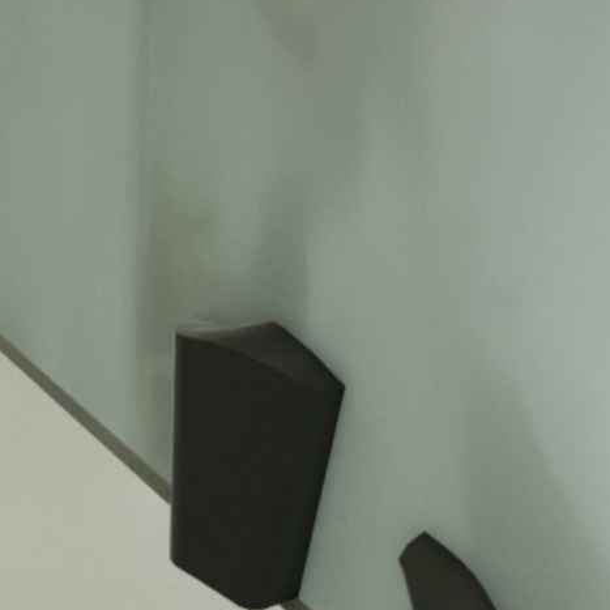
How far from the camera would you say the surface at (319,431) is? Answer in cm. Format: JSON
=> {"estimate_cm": 97}
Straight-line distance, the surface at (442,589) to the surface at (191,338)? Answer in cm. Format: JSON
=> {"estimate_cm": 29}
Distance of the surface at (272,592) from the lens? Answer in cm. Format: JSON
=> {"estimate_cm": 104}
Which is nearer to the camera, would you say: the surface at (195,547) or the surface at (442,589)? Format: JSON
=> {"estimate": "surface at (442,589)"}
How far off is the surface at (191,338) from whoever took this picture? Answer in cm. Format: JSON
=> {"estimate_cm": 101}
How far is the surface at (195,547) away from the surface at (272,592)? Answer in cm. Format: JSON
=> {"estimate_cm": 8}
